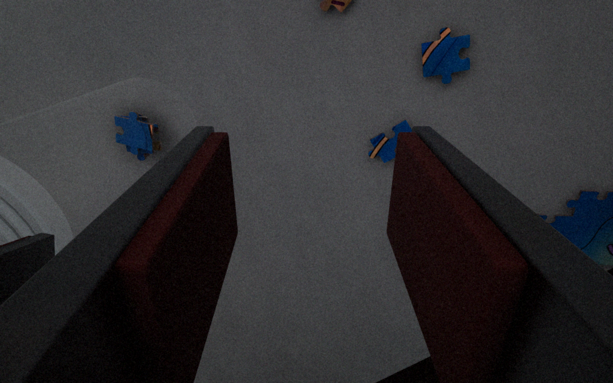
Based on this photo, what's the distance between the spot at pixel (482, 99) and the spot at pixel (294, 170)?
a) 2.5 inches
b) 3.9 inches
b
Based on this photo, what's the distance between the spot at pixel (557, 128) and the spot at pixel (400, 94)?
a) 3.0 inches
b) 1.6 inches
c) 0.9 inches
a
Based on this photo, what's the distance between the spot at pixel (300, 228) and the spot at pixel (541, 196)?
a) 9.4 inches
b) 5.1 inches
b
